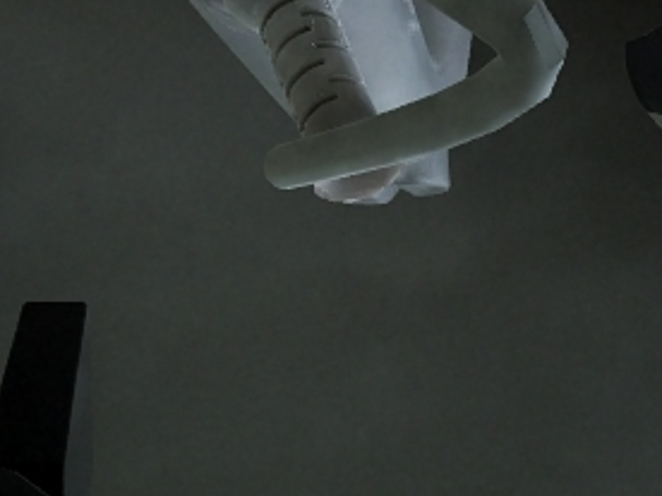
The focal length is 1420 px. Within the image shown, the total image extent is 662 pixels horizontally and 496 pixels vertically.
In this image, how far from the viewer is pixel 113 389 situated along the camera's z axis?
26.68 inches

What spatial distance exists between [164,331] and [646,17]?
0.861 feet

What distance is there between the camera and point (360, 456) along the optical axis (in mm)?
633

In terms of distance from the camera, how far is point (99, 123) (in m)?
0.713

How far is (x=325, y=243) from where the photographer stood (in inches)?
25.99

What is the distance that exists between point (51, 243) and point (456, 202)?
0.207 meters

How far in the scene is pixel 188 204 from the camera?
0.687 metres

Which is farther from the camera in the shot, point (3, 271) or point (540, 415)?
point (3, 271)

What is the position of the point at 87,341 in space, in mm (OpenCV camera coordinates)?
(-26, 10, 151)

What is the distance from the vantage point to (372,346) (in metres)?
0.642

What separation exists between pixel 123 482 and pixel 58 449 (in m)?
0.556

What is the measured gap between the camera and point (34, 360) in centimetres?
13.8

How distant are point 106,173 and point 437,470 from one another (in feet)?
0.732

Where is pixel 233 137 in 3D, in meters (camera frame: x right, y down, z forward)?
(-0.047, -0.054, 0.687)

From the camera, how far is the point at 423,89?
29.6cm
